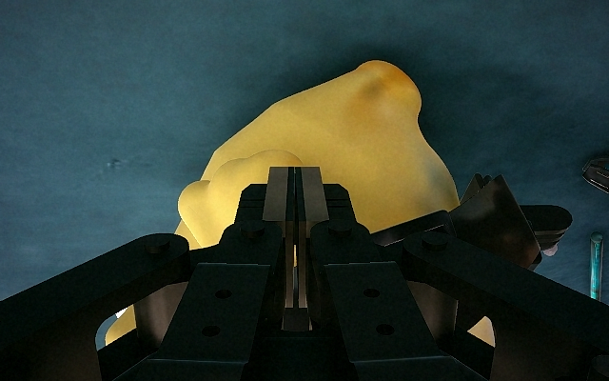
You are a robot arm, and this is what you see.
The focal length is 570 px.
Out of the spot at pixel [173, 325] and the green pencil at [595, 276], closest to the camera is the spot at pixel [173, 325].
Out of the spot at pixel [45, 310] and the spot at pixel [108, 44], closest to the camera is the spot at pixel [45, 310].
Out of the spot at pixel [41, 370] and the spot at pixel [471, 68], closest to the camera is the spot at pixel [41, 370].
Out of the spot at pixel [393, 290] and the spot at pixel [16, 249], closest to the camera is the spot at pixel [393, 290].
